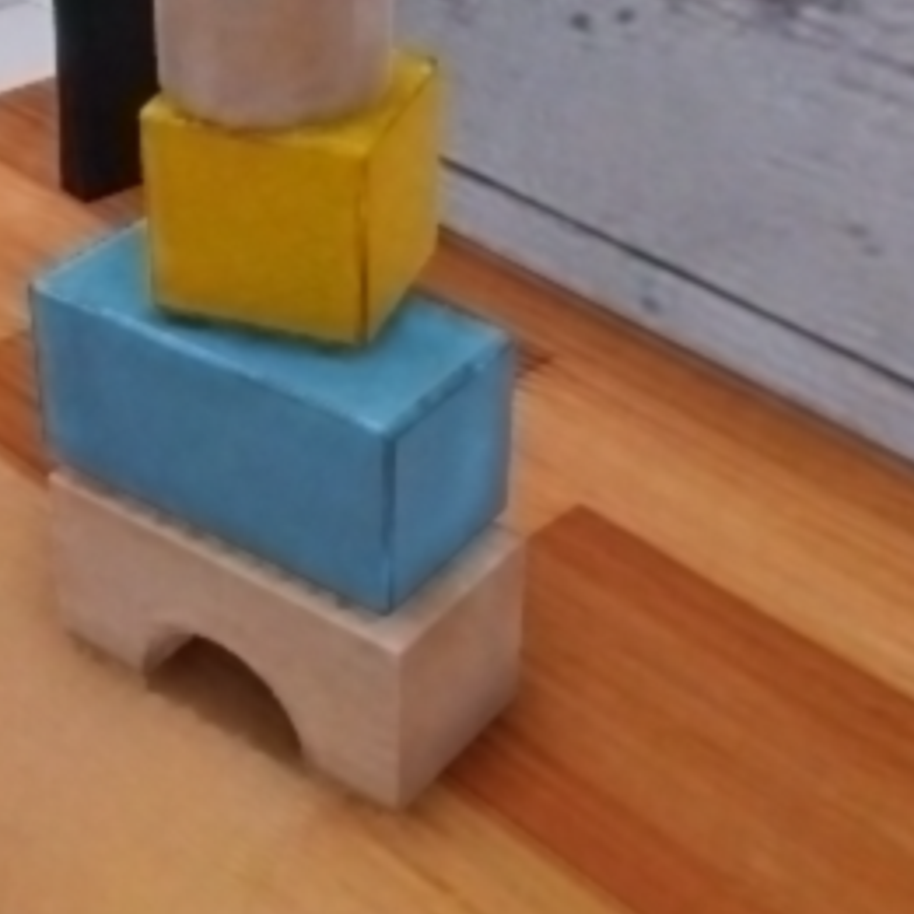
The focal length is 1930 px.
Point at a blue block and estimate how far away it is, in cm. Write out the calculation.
Pixel: (232, 453)
Edges: (31, 313), (507, 496)
Size in pixels = sqrt((507 - 31)**2 + (496 - 313)**2) = 510 px
Actual size ~ 6.8 cm
Distance = focal length * actual size / size in pixels = 1930 * 6.8 / 510 = 25.7 cm
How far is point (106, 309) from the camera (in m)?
0.250
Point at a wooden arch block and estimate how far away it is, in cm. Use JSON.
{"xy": [425, 695], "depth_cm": 24.9}
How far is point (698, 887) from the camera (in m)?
0.247
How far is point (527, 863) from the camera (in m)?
0.249
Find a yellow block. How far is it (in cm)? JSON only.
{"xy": [348, 246], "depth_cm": 23.5}
